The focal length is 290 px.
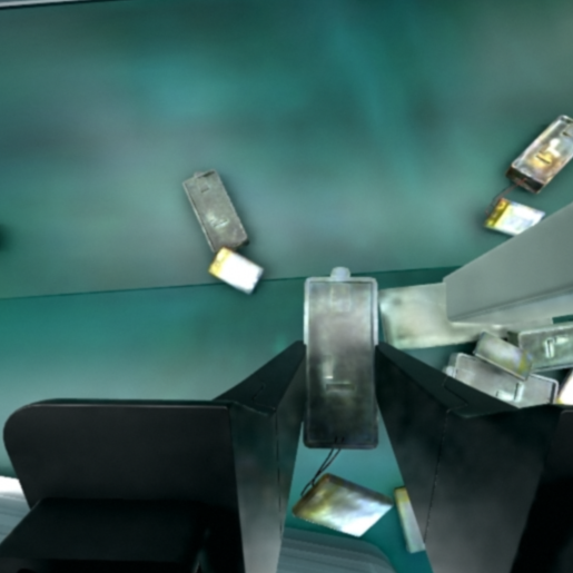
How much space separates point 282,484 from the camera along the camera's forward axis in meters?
0.064

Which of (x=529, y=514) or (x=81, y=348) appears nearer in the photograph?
(x=529, y=514)

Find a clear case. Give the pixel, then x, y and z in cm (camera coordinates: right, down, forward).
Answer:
(344, 337), at (2.1, 1.8, 10.1)

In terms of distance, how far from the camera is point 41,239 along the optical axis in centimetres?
22.6

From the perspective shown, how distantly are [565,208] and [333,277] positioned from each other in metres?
0.084

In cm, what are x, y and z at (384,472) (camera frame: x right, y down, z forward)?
(5.9, 11.1, 16.4)

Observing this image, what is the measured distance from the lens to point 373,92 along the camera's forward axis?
0.757ft

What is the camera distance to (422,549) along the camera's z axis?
150 millimetres

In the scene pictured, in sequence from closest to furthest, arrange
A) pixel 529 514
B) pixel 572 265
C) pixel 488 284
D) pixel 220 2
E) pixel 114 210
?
pixel 529 514 → pixel 572 265 → pixel 488 284 → pixel 114 210 → pixel 220 2

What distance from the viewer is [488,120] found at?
8.52 inches

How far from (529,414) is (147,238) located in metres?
0.230

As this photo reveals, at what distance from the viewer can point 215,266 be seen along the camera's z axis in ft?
0.629

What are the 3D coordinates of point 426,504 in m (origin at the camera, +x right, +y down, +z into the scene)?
(0.032, 0.049, 0.061)

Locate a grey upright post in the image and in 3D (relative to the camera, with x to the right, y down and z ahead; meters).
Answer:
(501,288), at (0.099, 0.001, 0.125)

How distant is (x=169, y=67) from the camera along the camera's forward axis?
252 mm

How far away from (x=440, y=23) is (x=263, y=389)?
0.325m

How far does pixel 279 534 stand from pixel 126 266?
0.199 metres

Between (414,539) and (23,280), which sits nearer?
(414,539)

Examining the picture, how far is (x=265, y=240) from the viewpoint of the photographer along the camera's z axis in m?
0.210
